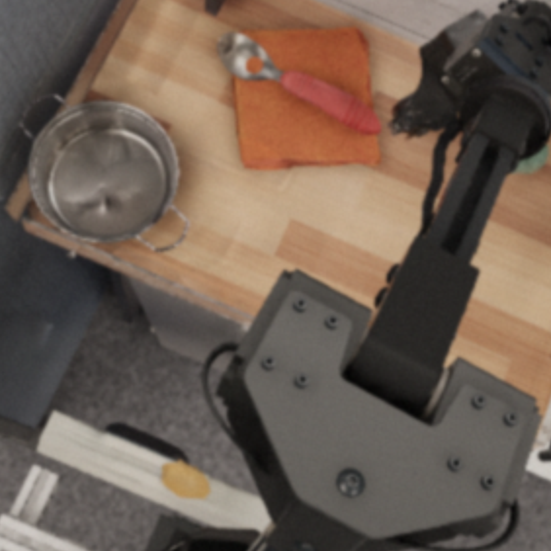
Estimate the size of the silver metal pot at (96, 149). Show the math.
True span ≈ 10.2 cm
Edges: (27, 164), (177, 180)
Apparent span = √((177 − 27)² + (180 − 164)²) = 151 px
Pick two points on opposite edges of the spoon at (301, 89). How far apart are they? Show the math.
True span ≈ 13.7 cm
Edges: (216, 43), (378, 132)
Apparent span = √((378 − 216)² + (132 − 43)²) = 185 px
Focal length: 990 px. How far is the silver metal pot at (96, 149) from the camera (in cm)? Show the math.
Distance from the camera = focal length × true span / apparent span = 990 × 10.2 / 151 = 66.9 cm
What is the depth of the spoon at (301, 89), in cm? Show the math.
Distance from the camera = focal length × true span / apparent span = 990 × 13.7 / 185 = 73.3 cm
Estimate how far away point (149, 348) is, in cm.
127.9
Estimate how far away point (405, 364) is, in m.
0.337
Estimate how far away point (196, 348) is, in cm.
114.2
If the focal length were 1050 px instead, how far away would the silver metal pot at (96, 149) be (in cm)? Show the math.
Distance from the camera = focal length × true span / apparent span = 1050 × 10.2 / 151 = 70.9 cm
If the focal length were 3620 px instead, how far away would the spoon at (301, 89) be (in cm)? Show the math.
Distance from the camera = focal length × true span / apparent span = 3620 × 13.7 / 185 = 268.1 cm
